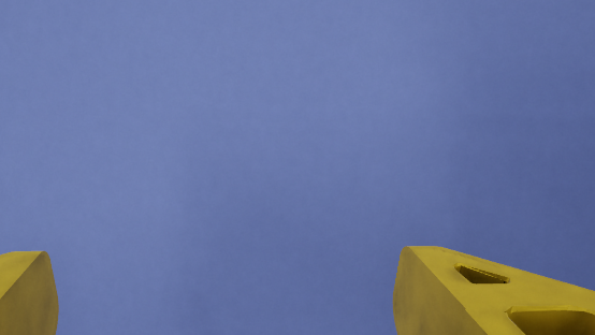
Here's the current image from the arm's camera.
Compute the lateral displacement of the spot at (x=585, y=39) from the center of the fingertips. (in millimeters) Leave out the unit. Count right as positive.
+98

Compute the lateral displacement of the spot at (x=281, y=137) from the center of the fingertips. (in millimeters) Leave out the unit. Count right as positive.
+15

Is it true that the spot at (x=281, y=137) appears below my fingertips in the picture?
no

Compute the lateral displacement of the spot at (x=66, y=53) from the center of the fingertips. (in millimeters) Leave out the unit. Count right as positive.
-42

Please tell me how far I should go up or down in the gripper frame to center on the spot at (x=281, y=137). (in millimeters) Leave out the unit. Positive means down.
+20

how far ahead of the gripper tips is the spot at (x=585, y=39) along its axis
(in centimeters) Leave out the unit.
8.2

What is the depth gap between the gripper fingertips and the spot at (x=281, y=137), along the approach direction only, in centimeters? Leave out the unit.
6.9

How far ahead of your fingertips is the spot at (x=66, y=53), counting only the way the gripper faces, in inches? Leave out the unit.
3.1

